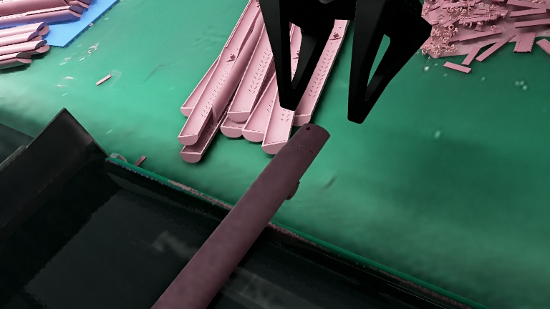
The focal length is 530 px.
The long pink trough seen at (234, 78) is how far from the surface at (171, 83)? 12.5 centimetres
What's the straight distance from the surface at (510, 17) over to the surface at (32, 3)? 80.4 centimetres
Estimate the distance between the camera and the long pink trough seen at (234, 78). 57.1 centimetres
